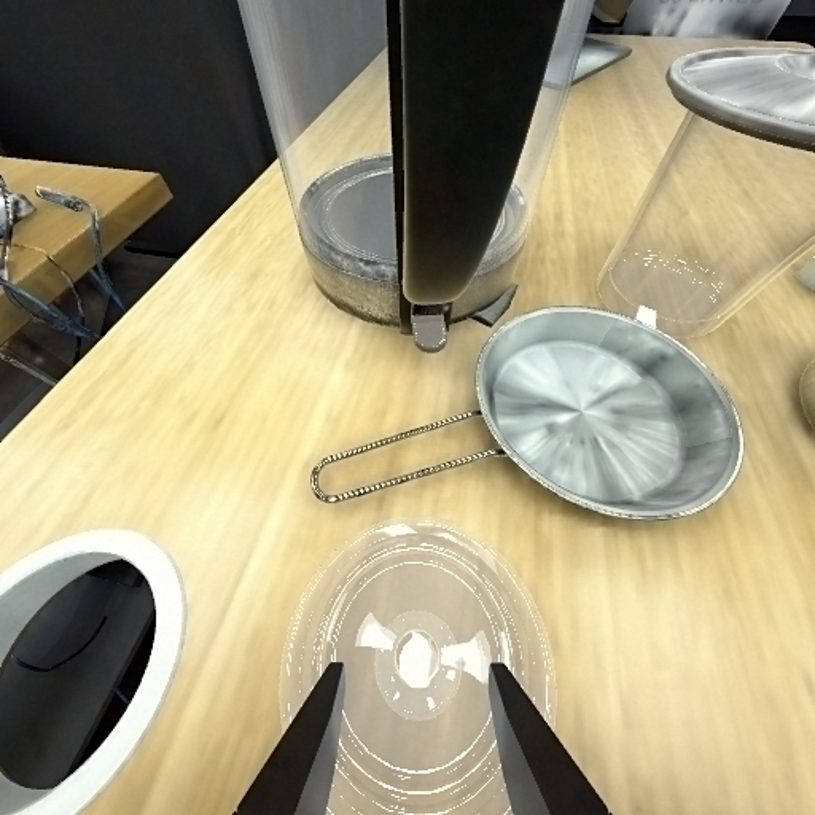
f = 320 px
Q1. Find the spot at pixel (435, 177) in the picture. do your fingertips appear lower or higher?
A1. Lower

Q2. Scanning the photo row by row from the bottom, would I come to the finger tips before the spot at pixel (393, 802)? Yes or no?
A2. No

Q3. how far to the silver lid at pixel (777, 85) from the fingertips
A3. 24.8 cm

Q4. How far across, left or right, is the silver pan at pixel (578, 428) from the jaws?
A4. 8.7 cm to the right

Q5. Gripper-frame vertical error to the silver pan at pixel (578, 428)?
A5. 4.8 cm up

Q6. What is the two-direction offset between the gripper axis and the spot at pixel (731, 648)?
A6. 11.9 cm to the right, then 1.9 cm down

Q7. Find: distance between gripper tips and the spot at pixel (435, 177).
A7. 13.5 cm

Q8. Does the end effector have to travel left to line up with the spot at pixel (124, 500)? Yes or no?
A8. Yes

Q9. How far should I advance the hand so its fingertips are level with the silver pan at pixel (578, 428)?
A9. 8.8 cm

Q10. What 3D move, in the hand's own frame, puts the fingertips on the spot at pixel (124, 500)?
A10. 13.6 cm to the left, then 2.0 cm up, then 6.4 cm forward

